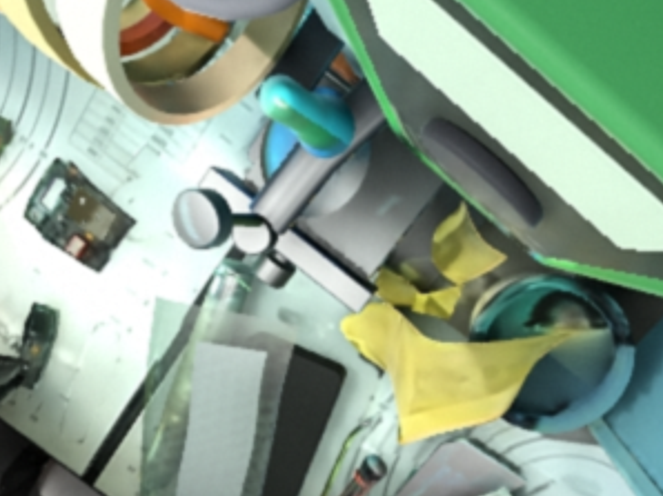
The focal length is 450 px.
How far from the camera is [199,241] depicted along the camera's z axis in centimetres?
15.7

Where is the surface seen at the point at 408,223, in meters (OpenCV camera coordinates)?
(0.043, -0.012, 0.232)

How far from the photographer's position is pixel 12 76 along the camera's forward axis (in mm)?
356

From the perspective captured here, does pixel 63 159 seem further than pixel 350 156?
Yes

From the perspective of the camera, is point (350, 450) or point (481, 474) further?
point (350, 450)

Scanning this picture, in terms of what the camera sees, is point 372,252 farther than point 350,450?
No

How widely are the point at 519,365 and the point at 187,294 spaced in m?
0.230

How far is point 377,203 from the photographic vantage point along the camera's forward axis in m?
0.236

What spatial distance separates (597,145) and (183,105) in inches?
5.12

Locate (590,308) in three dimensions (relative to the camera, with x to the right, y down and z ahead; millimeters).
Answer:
(139, 32, 214)

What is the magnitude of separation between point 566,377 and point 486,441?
0.091 metres

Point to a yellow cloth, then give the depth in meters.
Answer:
[434, 372], 0.217 meters

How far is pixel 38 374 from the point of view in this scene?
36.1cm

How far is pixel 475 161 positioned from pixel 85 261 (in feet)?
1.056

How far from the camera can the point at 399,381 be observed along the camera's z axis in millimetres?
247

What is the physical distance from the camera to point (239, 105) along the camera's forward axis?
0.314m

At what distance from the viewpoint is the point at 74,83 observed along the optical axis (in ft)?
1.128

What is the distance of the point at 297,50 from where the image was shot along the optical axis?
0.177m
